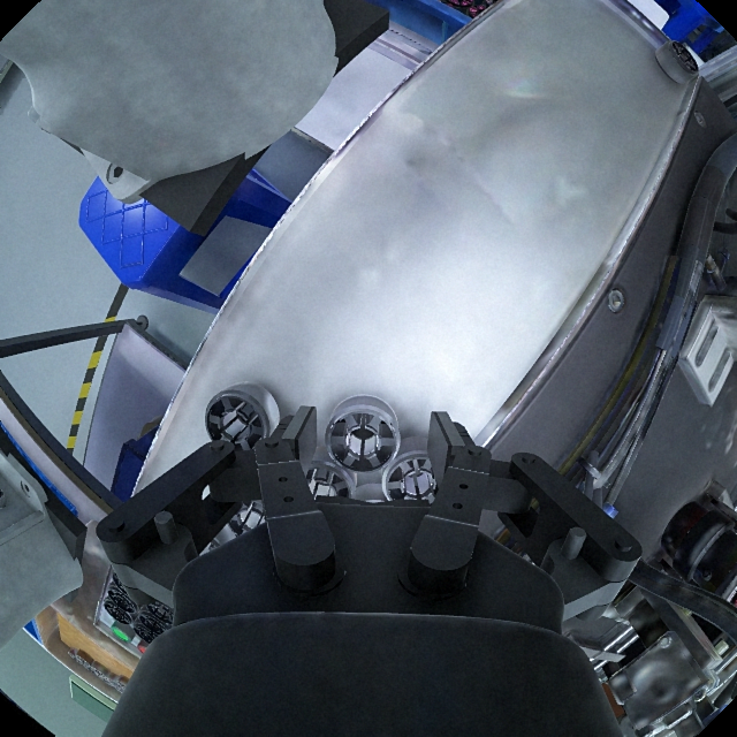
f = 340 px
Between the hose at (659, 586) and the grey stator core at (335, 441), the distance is 15.2 centimetres.
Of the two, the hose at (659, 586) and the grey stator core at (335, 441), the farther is the grey stator core.
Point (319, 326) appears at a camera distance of 16.8 centimetres.
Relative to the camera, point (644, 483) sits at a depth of 16.9 centimetres.
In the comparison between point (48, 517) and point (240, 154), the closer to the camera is point (240, 154).
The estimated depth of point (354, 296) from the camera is 16.5 centimetres.
